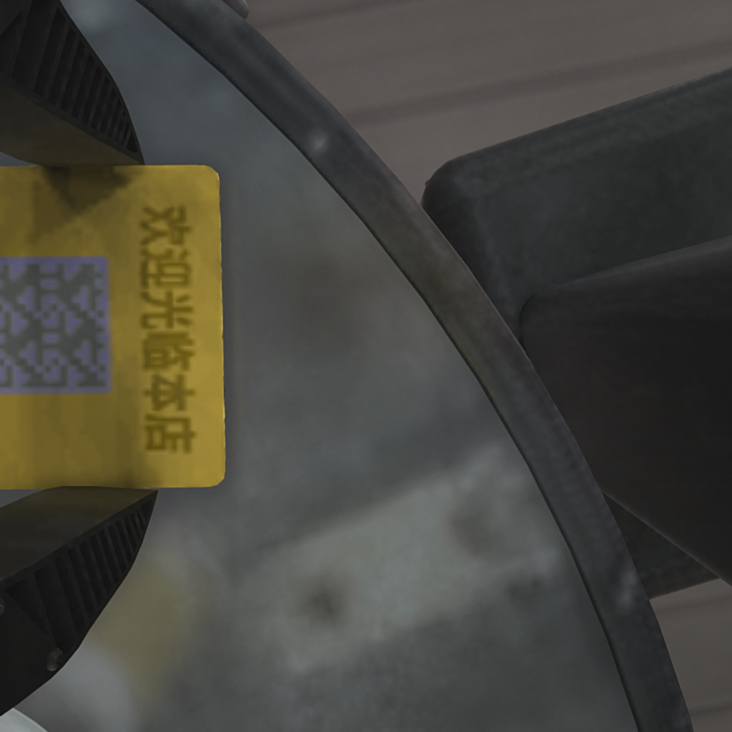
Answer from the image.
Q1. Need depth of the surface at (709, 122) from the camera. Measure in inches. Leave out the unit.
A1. 25.5

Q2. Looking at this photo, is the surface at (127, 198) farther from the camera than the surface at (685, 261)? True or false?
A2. false

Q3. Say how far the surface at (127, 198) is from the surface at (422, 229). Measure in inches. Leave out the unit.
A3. 2.8

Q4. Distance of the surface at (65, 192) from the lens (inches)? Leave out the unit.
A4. 6.6

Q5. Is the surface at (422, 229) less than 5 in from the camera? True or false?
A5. false

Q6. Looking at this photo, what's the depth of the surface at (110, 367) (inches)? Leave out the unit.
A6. 6.7

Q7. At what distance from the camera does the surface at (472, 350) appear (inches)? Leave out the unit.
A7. 6.8

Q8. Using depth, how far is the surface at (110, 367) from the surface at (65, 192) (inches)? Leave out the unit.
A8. 1.7

